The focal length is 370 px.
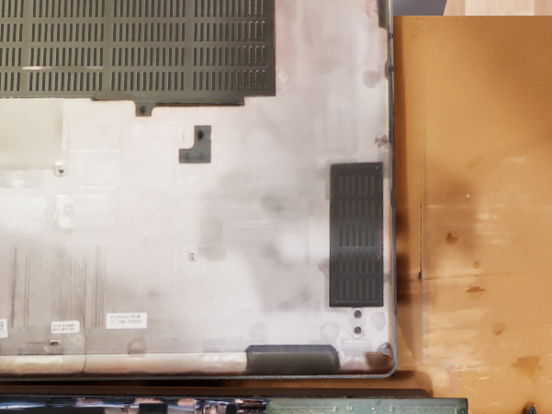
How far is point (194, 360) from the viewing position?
8.66 inches

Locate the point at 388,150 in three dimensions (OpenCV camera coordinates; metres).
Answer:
(0.064, -0.033, 0.205)

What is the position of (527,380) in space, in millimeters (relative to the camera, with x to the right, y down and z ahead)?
(141, 98, 188)

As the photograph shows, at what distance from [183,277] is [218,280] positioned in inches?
0.77

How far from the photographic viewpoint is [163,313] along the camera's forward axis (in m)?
0.226

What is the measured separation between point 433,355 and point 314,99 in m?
0.161

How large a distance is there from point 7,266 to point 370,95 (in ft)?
0.740

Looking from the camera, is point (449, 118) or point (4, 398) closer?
point (449, 118)

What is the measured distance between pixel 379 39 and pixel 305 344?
179 mm

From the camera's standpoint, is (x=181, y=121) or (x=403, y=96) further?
(x=181, y=121)

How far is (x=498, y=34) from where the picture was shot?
0.198 metres

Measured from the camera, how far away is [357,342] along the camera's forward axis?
20.4 cm

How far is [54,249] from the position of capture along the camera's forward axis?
23.9 centimetres

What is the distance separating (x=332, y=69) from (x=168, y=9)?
10.2cm

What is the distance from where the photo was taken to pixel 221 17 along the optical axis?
0.228 m

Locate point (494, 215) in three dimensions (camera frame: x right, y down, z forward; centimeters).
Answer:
(12.5, 0.5, 19.5)

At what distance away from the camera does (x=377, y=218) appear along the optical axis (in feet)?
0.671

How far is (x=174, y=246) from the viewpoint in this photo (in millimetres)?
226

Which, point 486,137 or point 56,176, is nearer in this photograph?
point 486,137

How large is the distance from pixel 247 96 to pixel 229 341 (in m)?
0.138

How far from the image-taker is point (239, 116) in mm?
223
